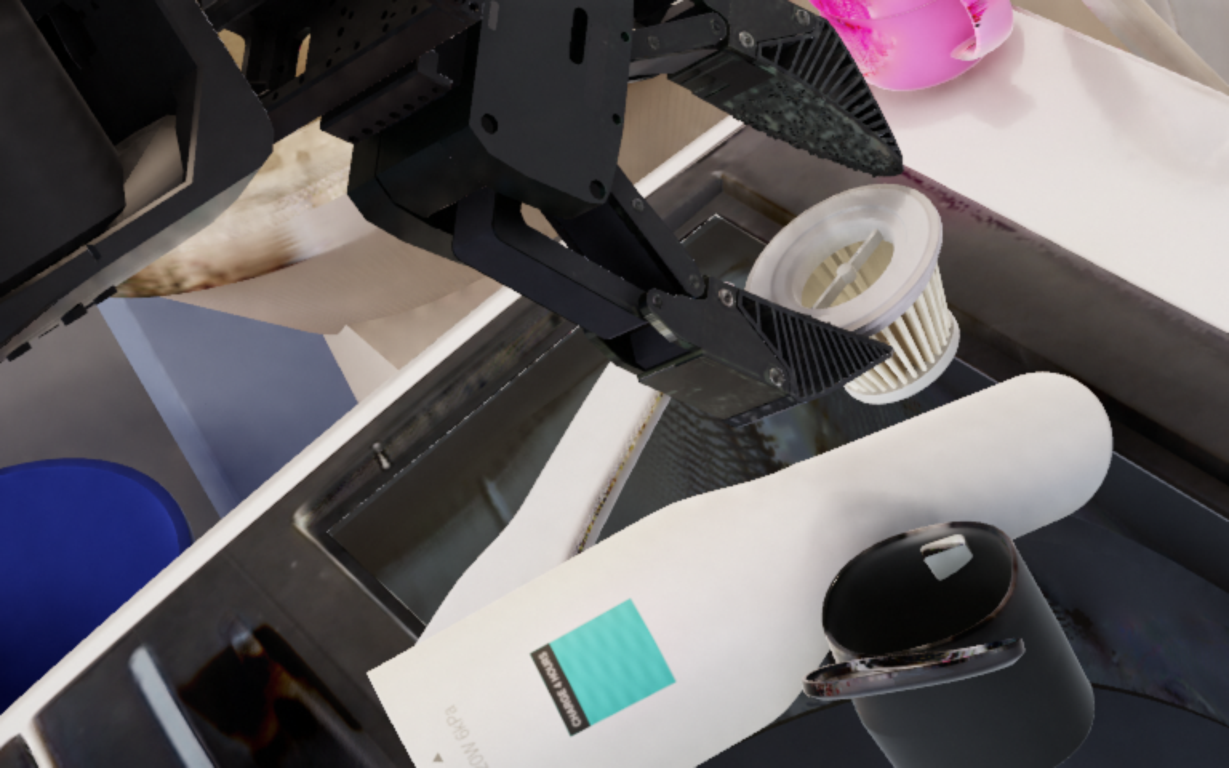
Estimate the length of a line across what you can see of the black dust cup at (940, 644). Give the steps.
True size ≈ 7.2 cm
Edge pixels: (828, 644), (1068, 644)
Size in pixels = 1068 - 828 = 240 px
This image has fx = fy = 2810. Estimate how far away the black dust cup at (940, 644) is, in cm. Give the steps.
Depth = focal length · true size / size in pixels = 2810 · 7.2 / 240 = 84.3 cm
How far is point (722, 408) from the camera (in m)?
0.770
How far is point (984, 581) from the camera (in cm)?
84.3
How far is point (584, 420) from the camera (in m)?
1.029
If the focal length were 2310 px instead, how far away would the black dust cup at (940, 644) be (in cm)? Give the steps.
Depth = focal length · true size / size in pixels = 2310 · 7.2 / 240 = 69.3 cm
